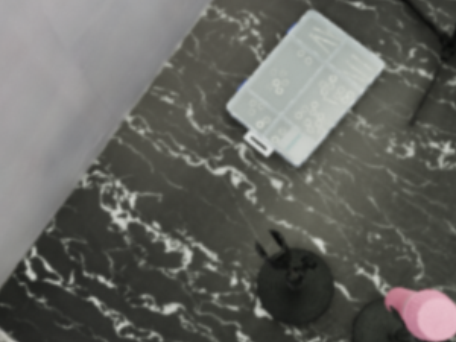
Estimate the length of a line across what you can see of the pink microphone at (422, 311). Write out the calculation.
Physical size ≈ 4.3 cm
Endpoints: (420, 338), (424, 290)
Size in the image = √((424 − 420)² + (338 − 290)²) = 48 px
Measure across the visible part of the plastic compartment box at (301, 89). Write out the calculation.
Physical size ≈ 14.6 cm
Endpoints: (266, 59), (338, 121)
Size in the image = √((338 − 266)² + (121 − 59)²) = 95 px
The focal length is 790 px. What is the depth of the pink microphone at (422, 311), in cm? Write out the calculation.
Distance = focal length × physical size / size in the image = 790 × 4.3 / 48 = 70.8 cm
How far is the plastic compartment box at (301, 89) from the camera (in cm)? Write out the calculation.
Distance = focal length × physical size / size in the image = 790 × 14.6 / 95 = 121.4 cm
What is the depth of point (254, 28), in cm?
124.6
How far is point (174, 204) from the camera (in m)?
1.22
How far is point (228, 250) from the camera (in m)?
1.19
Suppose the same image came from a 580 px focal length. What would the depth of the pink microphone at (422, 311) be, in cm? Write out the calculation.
Distance = focal length × physical size / size in the image = 580 × 4.3 / 48 = 52.0 cm
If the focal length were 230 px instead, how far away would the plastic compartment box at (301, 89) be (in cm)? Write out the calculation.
Distance = focal length × physical size / size in the image = 230 × 14.6 / 95 = 35.3 cm
